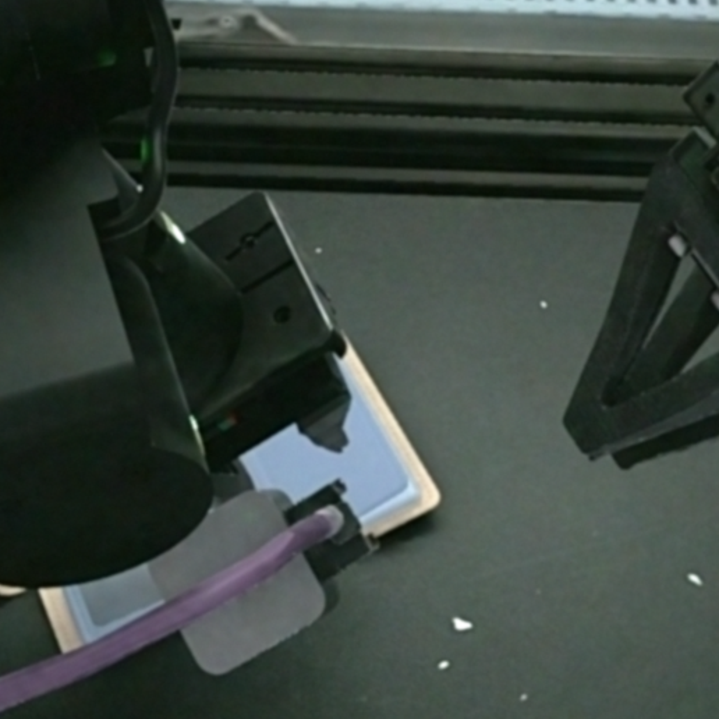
[request] Give the depth of the surface at (x=81, y=198) relative to the camera.
[reply] 29.1 cm or so.
[request] depth from camera for the surface at (x=452, y=519)
[reply] Estimated at 53.7 cm.
[request] Which is the far one, the surface at (x=633, y=282) or the surface at (x=49, y=615)?
[reply] My answer is the surface at (x=49, y=615).
[request] Of the surface at (x=517, y=77) and the surface at (x=626, y=520), which one is farther from the camera?
[reply] I think the surface at (x=517, y=77).
